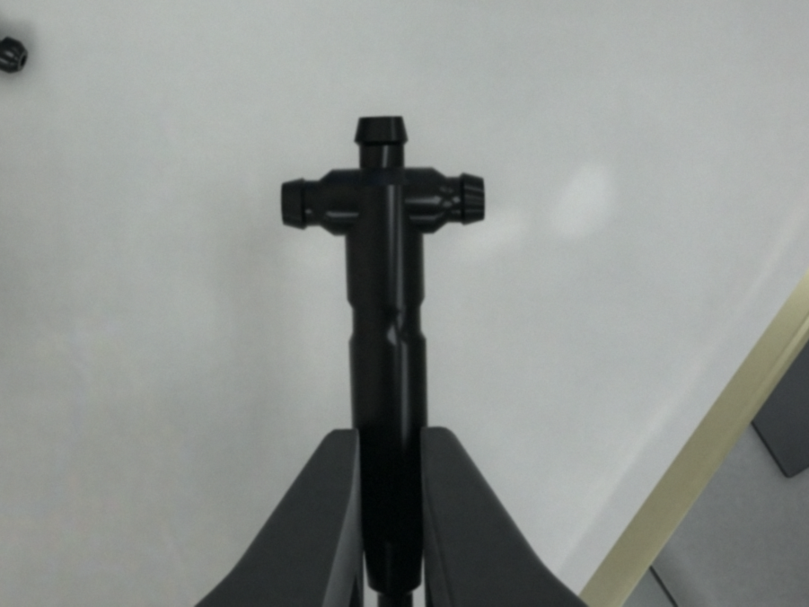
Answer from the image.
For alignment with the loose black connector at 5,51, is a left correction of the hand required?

Yes.

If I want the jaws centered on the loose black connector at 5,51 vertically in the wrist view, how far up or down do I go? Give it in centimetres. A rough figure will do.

2 cm up.

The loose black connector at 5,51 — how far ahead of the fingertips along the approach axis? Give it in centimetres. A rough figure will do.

8 cm.

